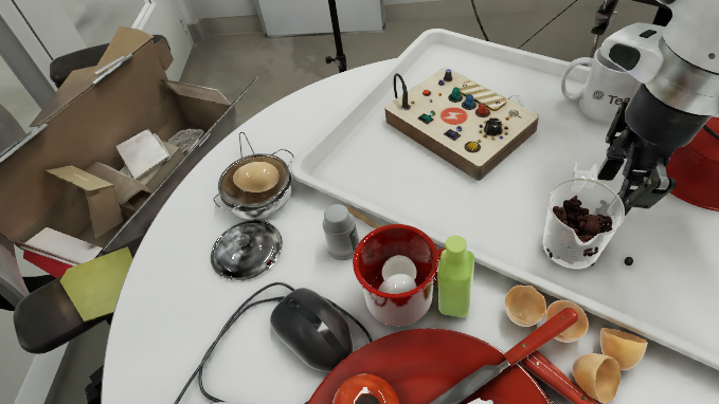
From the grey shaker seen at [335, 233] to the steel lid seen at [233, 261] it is 0.14 metres.
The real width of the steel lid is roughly 0.09 metres.
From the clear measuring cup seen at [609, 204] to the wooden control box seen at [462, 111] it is 0.27 metres.
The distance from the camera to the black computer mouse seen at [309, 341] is 0.49 metres.
